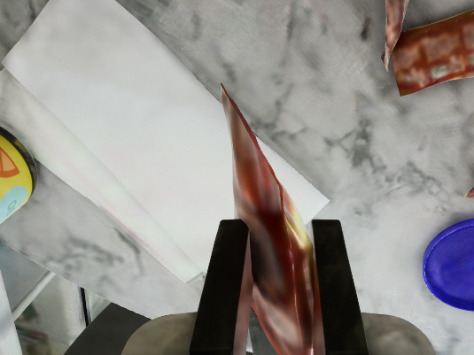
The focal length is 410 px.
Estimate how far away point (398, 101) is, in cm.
26.0
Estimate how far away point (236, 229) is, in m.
0.092
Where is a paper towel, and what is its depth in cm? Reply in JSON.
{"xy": [65, 145], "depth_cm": 31.0}
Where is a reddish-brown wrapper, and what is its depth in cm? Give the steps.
Position in the image: (437, 57)
Edges: (443, 19), (459, 78)
Span in the image = √((459 − 443)² + (78 − 19)²) = 61 px
Real span ≈ 3.6 cm
Distance = focal length × real span ÷ span in the image = 410 × 3.6 ÷ 61 = 24.2 cm
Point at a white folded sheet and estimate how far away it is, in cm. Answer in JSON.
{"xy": [92, 82], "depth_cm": 28.0}
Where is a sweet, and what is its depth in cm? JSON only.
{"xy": [255, 191], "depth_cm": 8.6}
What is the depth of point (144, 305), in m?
0.385
